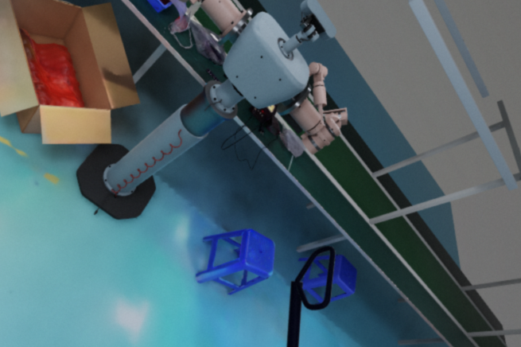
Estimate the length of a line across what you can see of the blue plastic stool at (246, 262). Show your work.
Actual span: about 44.6 cm
Edge pixels: (209, 255), (273, 268)
Span in the image = sqrt((273 - 209)^2 + (268 - 255)^2) = 65 px
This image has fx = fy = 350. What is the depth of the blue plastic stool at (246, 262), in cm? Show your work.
Distance from the camera = focal length * actual span / span in the image = 350 * 44.6 / 65 = 240.2 cm
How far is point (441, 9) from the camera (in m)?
2.225
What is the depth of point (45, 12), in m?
1.961
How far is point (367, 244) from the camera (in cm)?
265.4
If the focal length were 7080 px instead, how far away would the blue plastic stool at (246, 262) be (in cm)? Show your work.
Distance from the camera = focal length * actual span / span in the image = 7080 * 44.6 / 65 = 4858.0 cm
